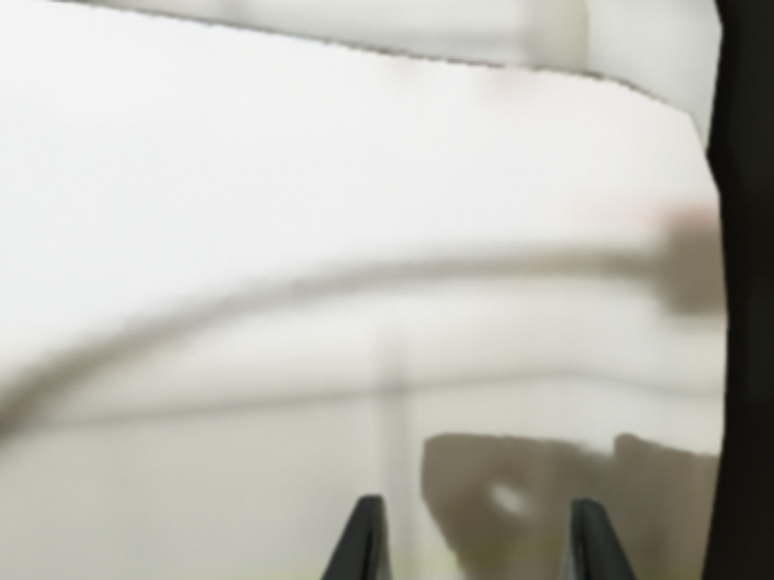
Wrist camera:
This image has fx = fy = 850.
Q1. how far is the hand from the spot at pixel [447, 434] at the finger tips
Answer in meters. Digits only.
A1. 0.019

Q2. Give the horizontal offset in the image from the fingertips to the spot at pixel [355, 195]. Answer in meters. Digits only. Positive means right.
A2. -0.016

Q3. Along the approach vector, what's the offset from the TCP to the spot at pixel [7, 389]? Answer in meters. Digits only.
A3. 0.011

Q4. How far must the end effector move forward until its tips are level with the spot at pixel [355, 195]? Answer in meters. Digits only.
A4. 0.023

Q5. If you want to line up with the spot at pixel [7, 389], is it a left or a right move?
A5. left

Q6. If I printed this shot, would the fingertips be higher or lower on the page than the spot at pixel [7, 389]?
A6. lower

